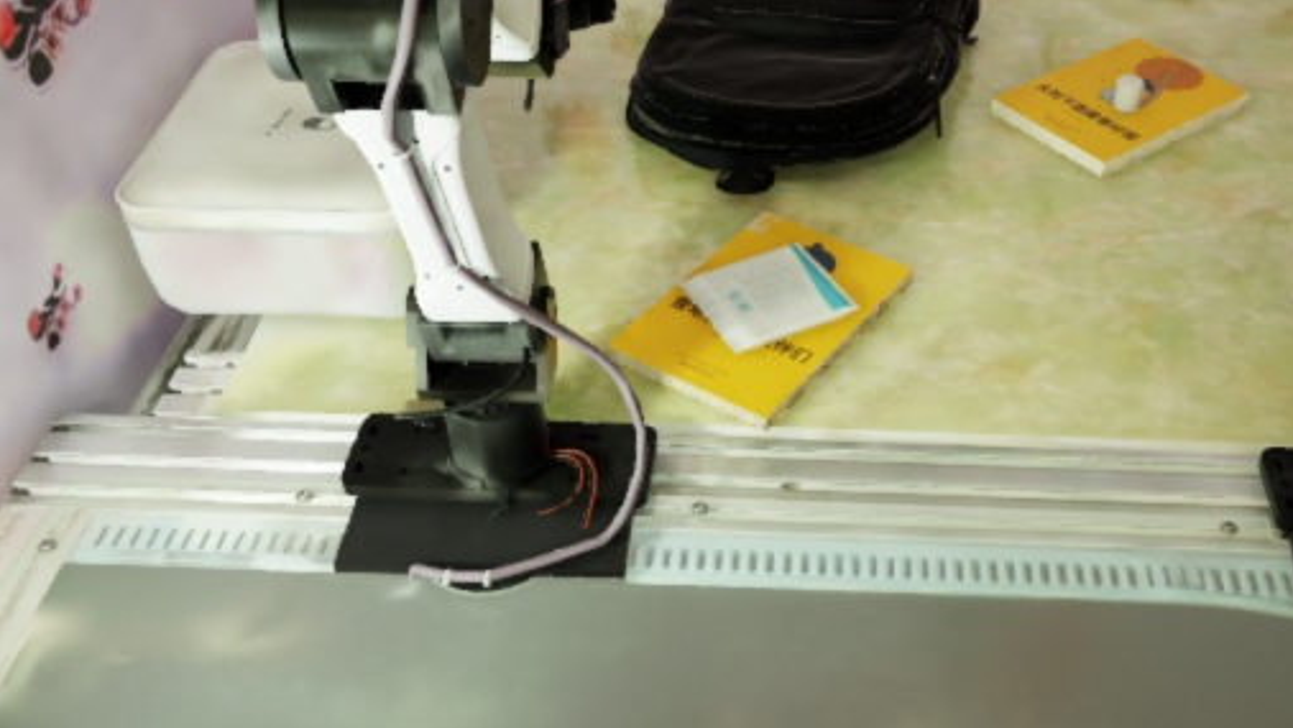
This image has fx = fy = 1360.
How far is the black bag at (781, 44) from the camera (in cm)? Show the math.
Physical size ~ 28.6 cm
Opposite edges: (652, 32), (960, 62)
Apparent size = sqrt((960 - 652)**2 + (62 - 32)**2) = 309 px
Depth = focal length * physical size / apparent size = 1360 * 28.6 / 309 = 125.9 cm
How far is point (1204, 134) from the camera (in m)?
1.266
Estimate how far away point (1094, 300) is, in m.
1.075
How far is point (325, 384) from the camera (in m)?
0.980
